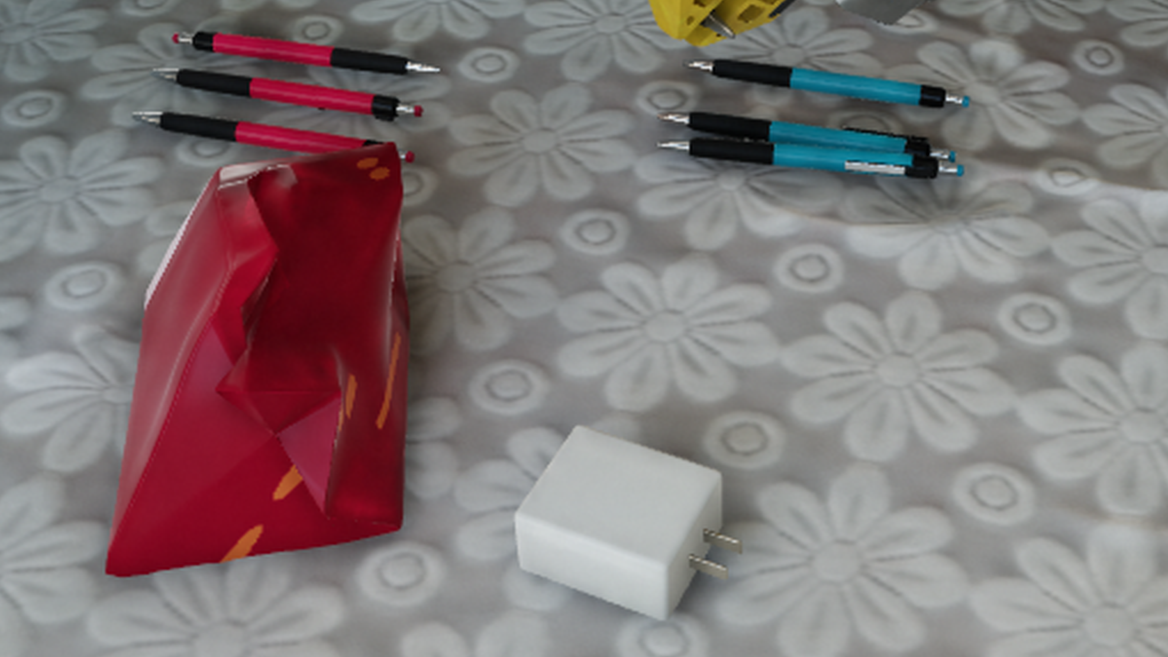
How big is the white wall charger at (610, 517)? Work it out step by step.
Real size ~ 6.7 cm
Edges: (531, 489), (707, 552)
Size in the image = sqrt((707 - 531)**2 + (552 - 489)**2) = 187 px
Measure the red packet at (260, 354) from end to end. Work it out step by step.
Real size ~ 15.4 cm
Edges: (254, 555), (266, 160)
Size in the image = sqrt((266 - 254)**2 + (555 - 160)**2) = 395 px
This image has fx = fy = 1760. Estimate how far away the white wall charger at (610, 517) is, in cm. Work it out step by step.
Depth = focal length * real size / size in the image = 1760 * 6.7 / 187 = 63.1 cm
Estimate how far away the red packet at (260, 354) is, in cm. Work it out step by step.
Depth = focal length * real size / size in the image = 1760 * 15.4 / 395 = 68.6 cm
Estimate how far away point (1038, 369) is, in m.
0.71
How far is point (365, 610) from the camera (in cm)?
61.9
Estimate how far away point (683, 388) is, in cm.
70.4
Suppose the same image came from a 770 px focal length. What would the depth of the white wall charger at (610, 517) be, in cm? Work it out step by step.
Depth = focal length * real size / size in the image = 770 * 6.7 / 187 = 27.6 cm
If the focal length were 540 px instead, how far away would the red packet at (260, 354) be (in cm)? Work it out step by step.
Depth = focal length * real size / size in the image = 540 * 15.4 / 395 = 21.1 cm
